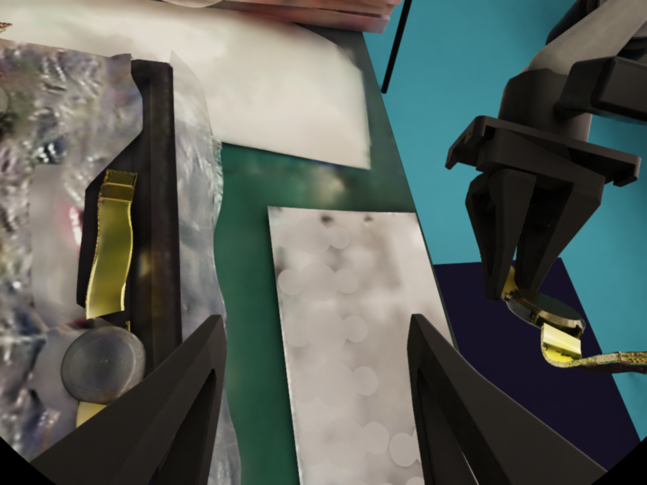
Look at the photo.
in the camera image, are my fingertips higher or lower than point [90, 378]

Higher.

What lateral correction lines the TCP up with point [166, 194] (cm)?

9.0 left

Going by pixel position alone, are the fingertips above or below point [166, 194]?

Below.

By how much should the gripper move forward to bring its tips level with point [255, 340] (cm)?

17.5

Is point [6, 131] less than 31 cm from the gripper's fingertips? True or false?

True.

